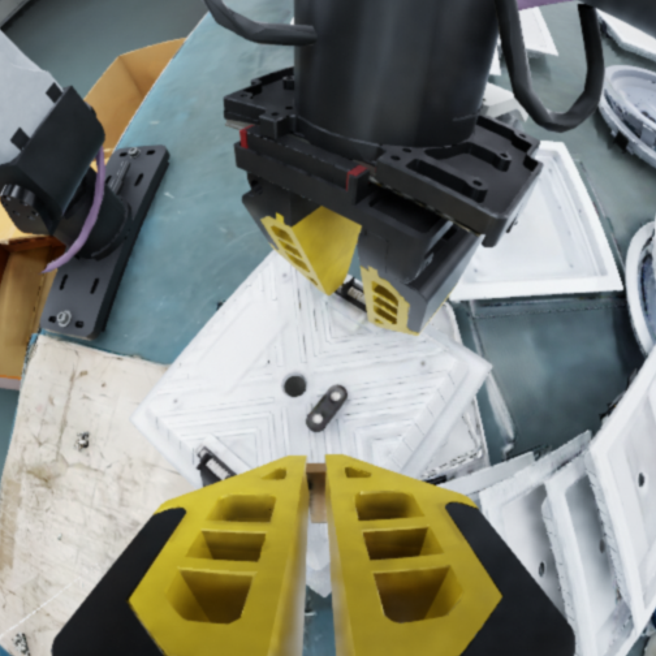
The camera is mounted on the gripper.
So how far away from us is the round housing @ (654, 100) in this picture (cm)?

Close to 30.6 centimeters.

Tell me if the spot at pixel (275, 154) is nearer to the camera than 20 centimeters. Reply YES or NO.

YES

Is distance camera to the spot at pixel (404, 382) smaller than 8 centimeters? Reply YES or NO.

NO

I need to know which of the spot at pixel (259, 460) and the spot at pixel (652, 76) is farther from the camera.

That would be the spot at pixel (652, 76).

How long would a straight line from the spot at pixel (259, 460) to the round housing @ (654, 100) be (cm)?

55.7 centimeters or so.

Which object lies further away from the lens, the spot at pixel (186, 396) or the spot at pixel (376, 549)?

The spot at pixel (186, 396) lies farther out.

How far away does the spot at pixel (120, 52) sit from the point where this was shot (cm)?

About 125.7 centimeters from the camera.

